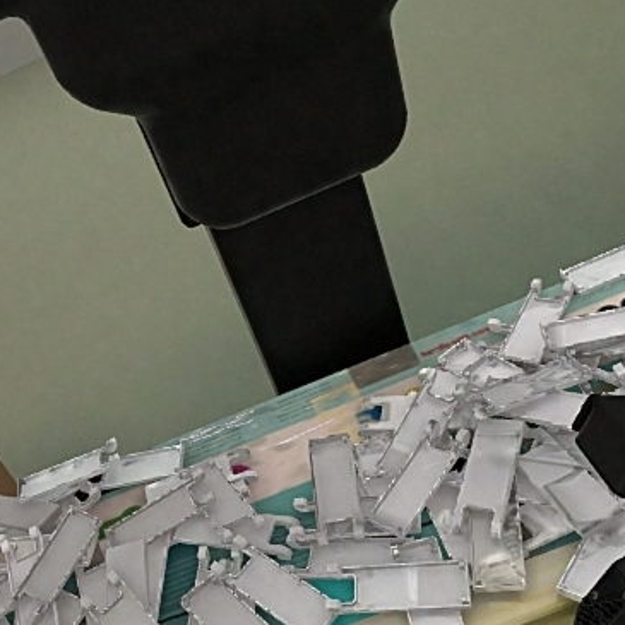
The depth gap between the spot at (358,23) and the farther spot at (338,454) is 23 cm.
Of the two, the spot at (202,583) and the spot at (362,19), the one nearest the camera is the spot at (362,19).
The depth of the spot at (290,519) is 82 cm.
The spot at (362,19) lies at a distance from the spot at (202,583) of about 45 cm.
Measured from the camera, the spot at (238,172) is 66 cm away.
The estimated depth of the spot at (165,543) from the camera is 83 cm.
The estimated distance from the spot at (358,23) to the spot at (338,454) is 38 cm.
